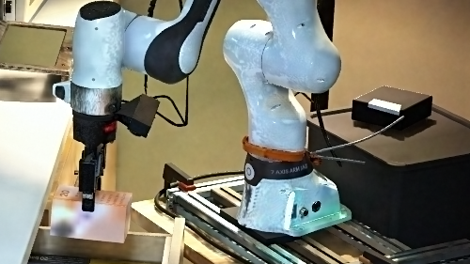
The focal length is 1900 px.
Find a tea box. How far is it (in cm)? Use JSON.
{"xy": [110, 219], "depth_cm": 324.6}
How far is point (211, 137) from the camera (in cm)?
518.8
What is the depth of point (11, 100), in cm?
401.1
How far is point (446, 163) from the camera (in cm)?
364.7
